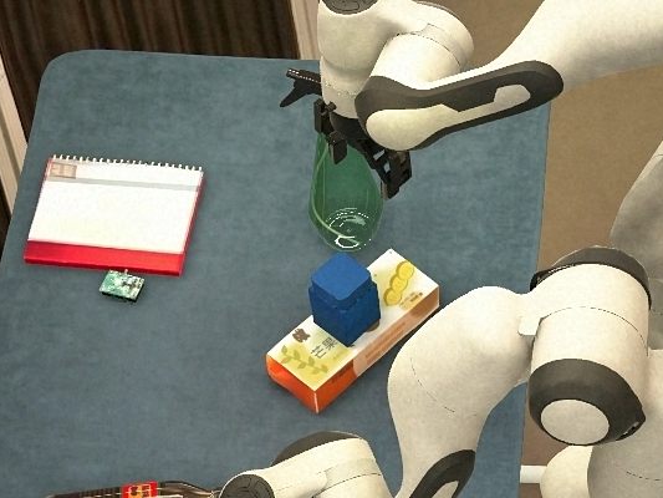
measured depth of point <631, 30> (m) = 2.82
nearer of point <470, 423> and the blue box near <330, 294> = point <470, 423>
camera range to the small green circuit board near <133, 288> (m) = 3.56
foreground pick, point <310, 394> vs point <418, 413> = point <418, 413>
point <77, 193> depth (m) = 3.67
depth of point <391, 250> (m) = 3.52
point <625, 421> camera depth (m) = 2.58
